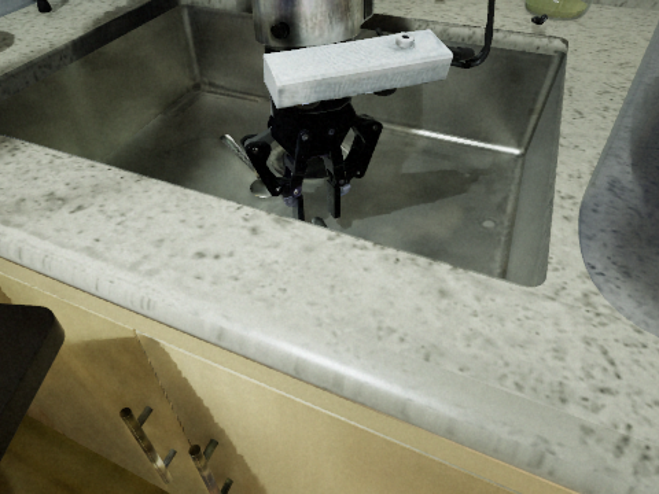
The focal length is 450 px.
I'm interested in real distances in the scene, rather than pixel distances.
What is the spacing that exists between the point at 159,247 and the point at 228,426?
0.225m

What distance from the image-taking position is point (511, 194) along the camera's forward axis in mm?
559

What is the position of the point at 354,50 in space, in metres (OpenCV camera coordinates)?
(0.017, -0.139, 0.319)

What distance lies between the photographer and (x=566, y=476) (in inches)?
7.81

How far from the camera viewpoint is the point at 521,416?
0.207 m

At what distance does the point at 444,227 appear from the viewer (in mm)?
517

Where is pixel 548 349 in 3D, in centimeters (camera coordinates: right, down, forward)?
(10.8, 5.1, 23.1)

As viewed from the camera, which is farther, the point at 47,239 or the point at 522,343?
the point at 47,239

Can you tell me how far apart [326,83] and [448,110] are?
0.361 metres

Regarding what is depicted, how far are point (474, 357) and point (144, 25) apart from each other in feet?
2.015

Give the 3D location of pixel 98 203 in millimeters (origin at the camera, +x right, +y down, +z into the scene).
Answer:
(-160, -30, 299)

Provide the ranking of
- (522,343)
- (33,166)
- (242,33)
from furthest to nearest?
1. (242,33)
2. (33,166)
3. (522,343)

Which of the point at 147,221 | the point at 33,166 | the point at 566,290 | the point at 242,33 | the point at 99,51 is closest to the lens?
the point at 566,290

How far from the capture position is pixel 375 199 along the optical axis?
55.1 centimetres

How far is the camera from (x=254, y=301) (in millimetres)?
245

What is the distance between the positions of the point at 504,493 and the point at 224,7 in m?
0.654

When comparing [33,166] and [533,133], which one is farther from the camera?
[533,133]

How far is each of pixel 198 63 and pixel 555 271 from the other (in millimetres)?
641

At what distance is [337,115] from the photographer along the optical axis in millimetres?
415

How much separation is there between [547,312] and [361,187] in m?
0.347

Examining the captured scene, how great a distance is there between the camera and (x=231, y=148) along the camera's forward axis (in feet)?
1.997

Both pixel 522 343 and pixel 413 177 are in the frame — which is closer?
pixel 522 343

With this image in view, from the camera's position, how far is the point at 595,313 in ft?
0.814
